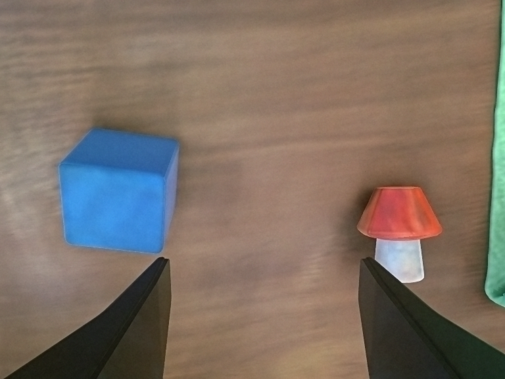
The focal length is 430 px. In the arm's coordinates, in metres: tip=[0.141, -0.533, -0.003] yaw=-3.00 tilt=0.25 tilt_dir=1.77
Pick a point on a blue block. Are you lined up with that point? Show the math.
Blue block: at (112, 184)
Spot straight below the gripper: (258, 177)
Gap right in the image ≈ -0.043 m
Gap up in the image ≈ 0.013 m
Image right, in the arm's axes = (cos(yaw), sin(yaw)) = (cos(-3.00), sin(-3.00)) = (-0.990, -0.141)
Image up, in the arm's axes = (-sin(yaw), cos(yaw)) = (0.141, -0.990)
Move = gap right × image right + gap up × image up = -0.043 × (-0.990, -0.141) + 0.013 × (0.141, -0.990) = (0.044, -0.007) m
New position = tip + move = (0.141, -0.533) + (0.044, -0.007) = (0.185, -0.540) m
Length of the move = √(0.044² + (-0.007)²) = 0.045 m
Lined up (within 0.02 m)? 0.045 ≥ 0.02, so no
